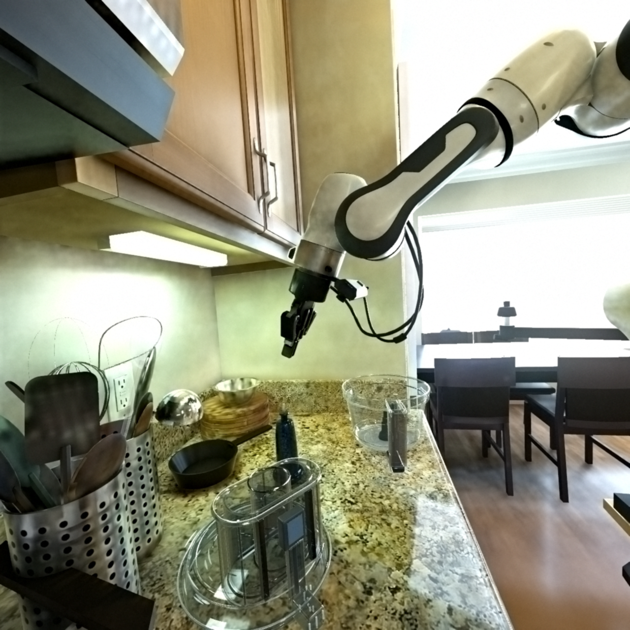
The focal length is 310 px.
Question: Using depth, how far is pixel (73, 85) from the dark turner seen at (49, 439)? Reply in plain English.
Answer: 14.8 inches

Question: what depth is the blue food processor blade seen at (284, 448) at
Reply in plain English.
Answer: 23.9 inches.

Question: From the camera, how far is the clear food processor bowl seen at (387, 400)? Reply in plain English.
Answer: About 25.8 inches from the camera.

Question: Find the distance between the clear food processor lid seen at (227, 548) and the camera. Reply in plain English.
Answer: 13.4 inches or so.

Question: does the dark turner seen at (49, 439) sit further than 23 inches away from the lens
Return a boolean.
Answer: false

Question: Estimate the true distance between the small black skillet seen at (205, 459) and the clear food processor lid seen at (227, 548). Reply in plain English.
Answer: 16.7 inches or so.

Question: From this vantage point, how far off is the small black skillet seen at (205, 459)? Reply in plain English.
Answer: Close to 28.5 inches.

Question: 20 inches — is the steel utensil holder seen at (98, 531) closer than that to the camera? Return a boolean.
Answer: true

